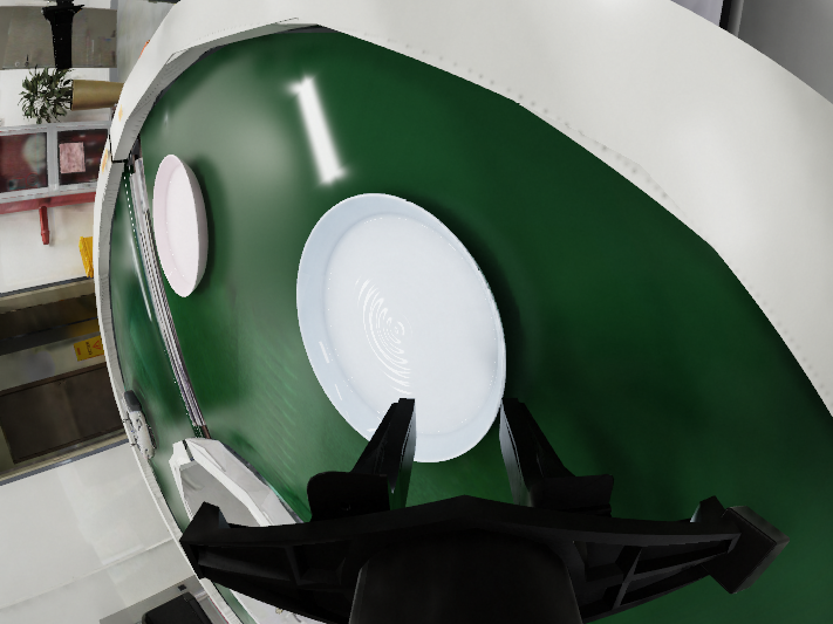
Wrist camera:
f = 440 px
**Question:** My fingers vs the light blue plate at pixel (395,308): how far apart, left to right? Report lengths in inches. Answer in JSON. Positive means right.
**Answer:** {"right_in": -1.5}

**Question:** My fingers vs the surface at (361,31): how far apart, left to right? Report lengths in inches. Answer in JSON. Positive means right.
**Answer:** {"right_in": -2.1}

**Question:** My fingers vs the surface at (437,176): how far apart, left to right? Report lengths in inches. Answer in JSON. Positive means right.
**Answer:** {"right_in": -0.4}

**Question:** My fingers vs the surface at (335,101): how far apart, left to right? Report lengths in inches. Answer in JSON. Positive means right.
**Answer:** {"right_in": -3.4}

